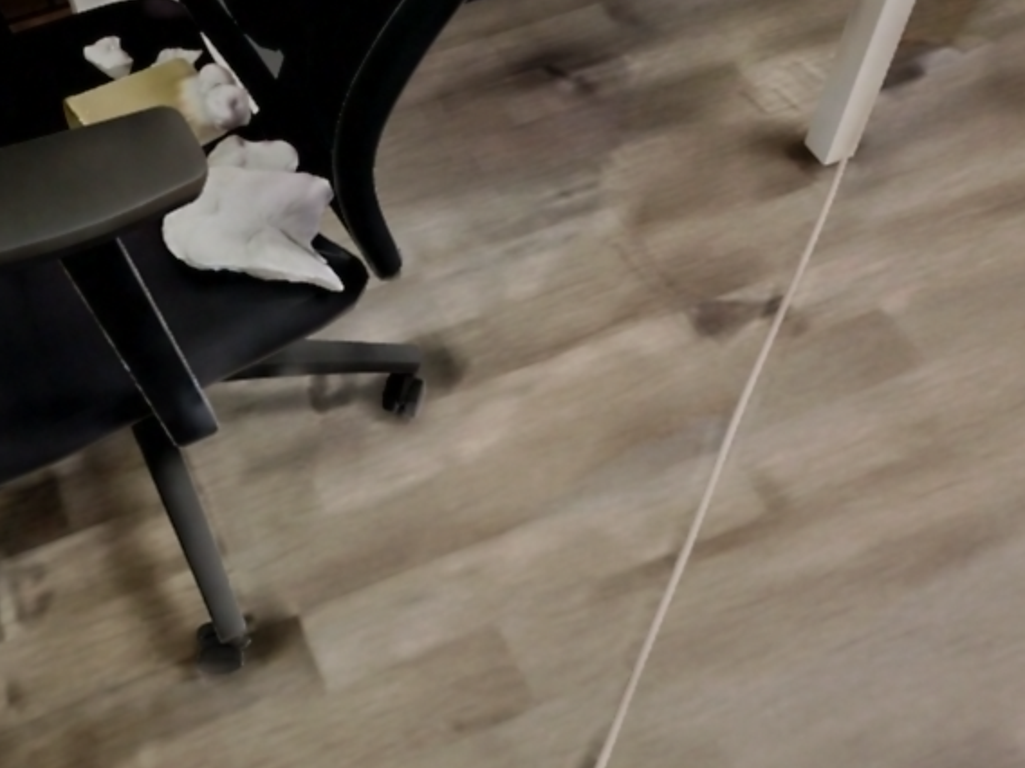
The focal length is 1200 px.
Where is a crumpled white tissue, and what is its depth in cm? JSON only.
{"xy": [221, 100], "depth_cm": 116.9}
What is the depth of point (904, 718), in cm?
128.0
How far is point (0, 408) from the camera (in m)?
1.034
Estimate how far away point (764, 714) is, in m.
1.288
